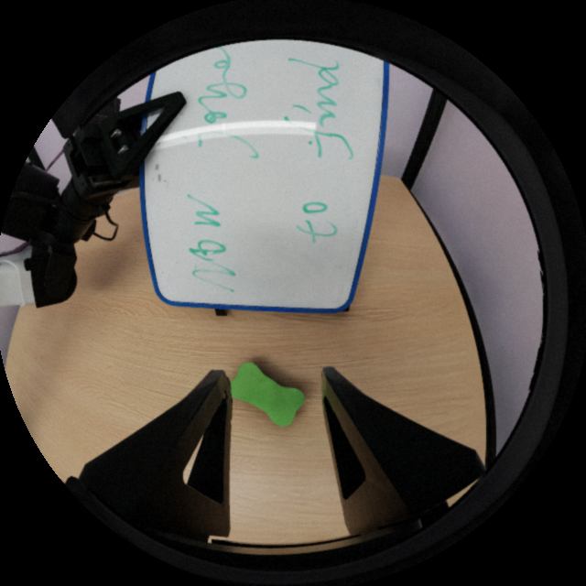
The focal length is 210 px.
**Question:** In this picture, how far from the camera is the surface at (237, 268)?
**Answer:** 18.2 cm

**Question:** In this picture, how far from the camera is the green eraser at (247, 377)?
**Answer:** 18.1 cm

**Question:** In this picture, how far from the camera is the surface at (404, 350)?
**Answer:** 21.4 cm

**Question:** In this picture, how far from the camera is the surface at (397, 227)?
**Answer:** 31.9 cm

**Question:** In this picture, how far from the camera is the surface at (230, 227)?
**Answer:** 16.2 cm

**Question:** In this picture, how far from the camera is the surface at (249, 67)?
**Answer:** 8.9 cm

